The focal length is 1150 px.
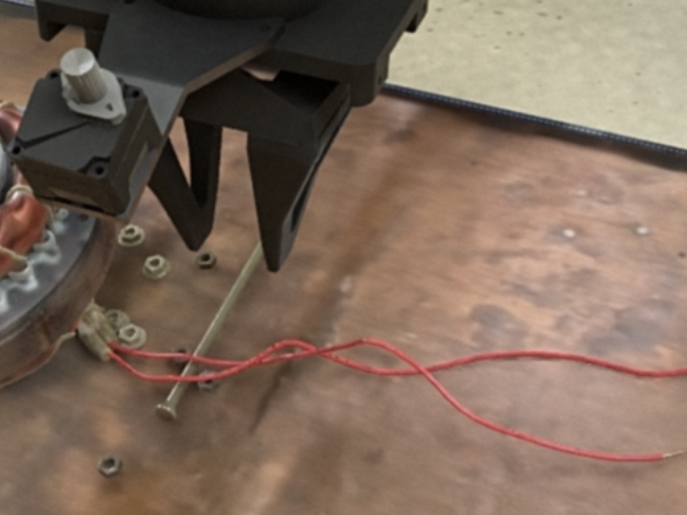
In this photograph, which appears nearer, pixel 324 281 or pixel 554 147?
pixel 324 281

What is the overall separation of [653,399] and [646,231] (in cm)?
8.1

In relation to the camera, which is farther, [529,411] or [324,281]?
[324,281]

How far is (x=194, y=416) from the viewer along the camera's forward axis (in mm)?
402

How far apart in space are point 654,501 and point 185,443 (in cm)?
15.5

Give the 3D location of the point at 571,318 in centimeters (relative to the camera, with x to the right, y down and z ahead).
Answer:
(8.2, 2.2, 41.9)

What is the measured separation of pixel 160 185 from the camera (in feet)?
1.18

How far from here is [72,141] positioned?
25.2cm

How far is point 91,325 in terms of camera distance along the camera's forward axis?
1.398 ft

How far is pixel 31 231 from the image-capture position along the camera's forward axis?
1.252 ft

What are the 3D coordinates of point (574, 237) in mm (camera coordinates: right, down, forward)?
(89, -8, 448)

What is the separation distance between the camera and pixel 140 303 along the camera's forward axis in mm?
443

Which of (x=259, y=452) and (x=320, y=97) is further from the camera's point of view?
(x=259, y=452)

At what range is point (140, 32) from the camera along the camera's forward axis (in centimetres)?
30.0

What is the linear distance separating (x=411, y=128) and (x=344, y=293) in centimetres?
10.0

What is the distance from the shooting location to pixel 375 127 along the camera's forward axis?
1.659 ft

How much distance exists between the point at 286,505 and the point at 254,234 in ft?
0.42
